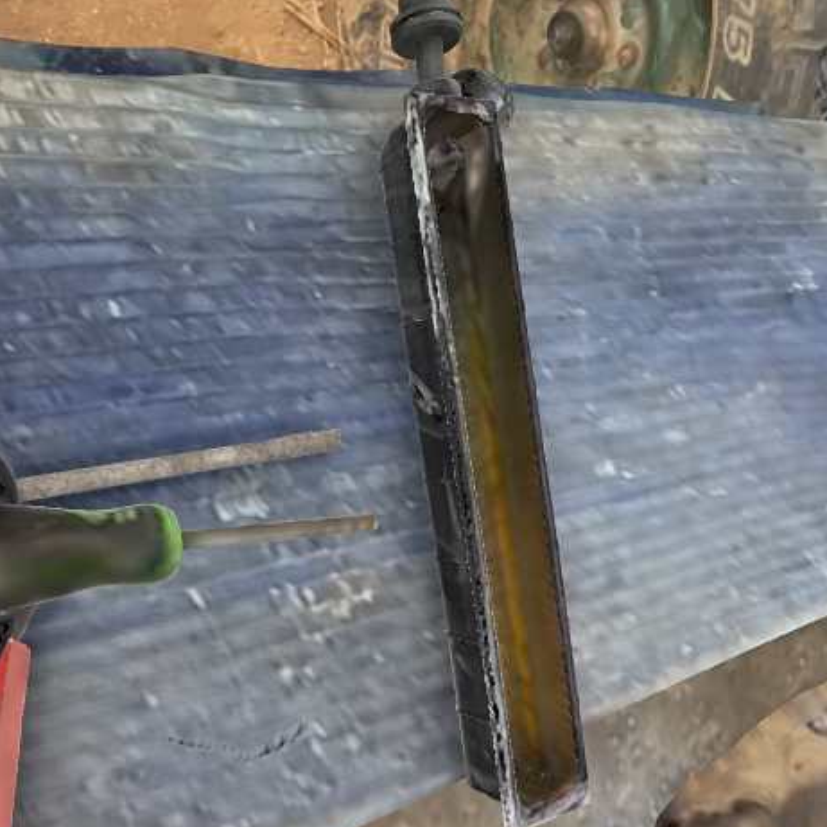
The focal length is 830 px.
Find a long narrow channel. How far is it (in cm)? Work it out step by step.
Pixel: (481, 383)
Edge pixels: (414, 411), (535, 398)
Size in pixels = √((535 - 414)² + (411 - 398)²) = 122 px
True size ≈ 4.7 cm
Depth = focal length × true size / size in pixels = 830 × 4.7 / 122 = 32.0 cm
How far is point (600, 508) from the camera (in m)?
0.395
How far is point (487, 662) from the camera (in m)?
0.307
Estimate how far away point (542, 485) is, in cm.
32.0
